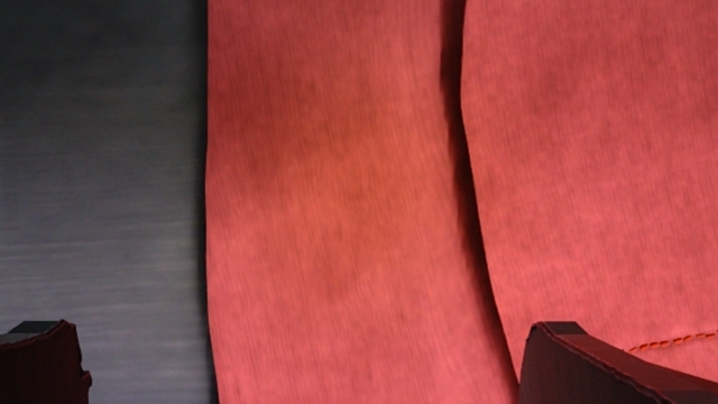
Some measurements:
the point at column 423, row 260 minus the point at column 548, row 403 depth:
2 in.
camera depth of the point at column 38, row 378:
3 in.
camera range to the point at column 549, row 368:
3 in.
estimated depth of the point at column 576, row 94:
5 in.
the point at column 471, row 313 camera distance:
5 in.
